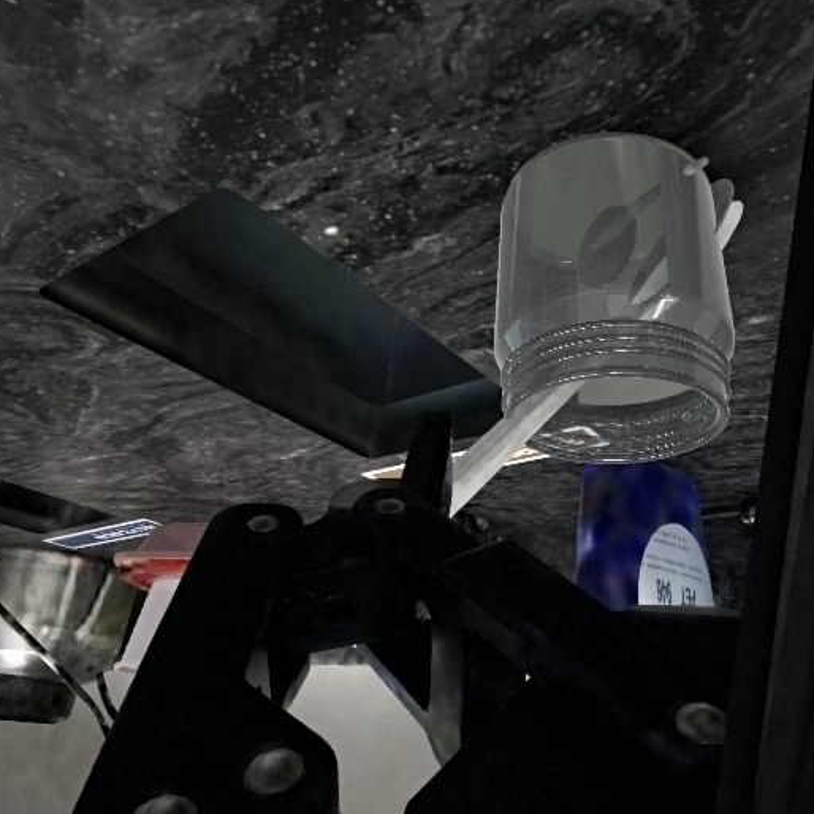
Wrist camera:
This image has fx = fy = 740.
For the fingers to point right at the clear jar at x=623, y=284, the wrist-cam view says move up.
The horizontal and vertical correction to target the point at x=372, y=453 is 120 millimeters to the left and 159 millimeters down.
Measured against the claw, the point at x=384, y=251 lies left.
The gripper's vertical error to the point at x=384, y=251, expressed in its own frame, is 14 millimeters up.
